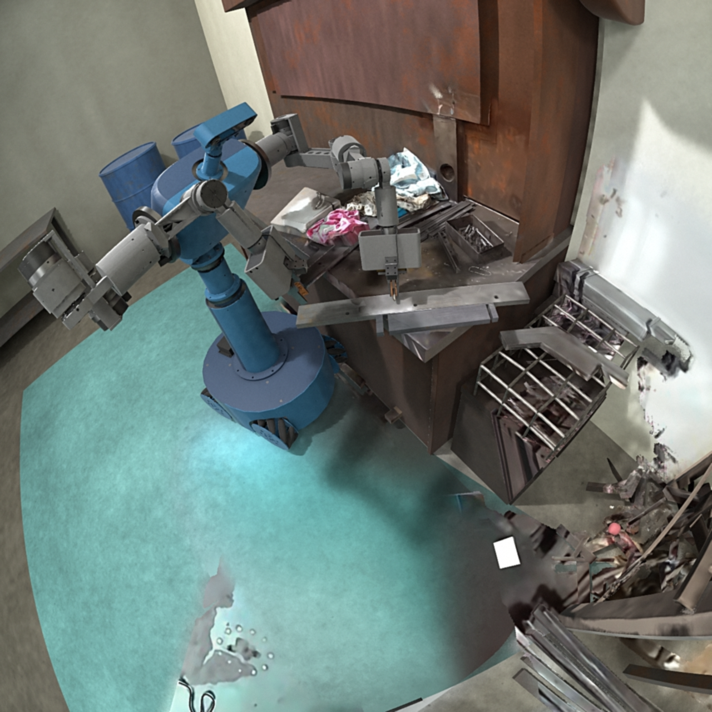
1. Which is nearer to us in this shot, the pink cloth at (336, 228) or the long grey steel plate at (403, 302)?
For the pink cloth at (336, 228) versus the long grey steel plate at (403, 302), closer to the camera is the long grey steel plate.
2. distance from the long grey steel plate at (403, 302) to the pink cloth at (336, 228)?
Going straight from the long grey steel plate at (403, 302) to the pink cloth at (336, 228) covers 349 millimetres.
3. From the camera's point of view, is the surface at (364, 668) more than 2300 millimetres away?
No.
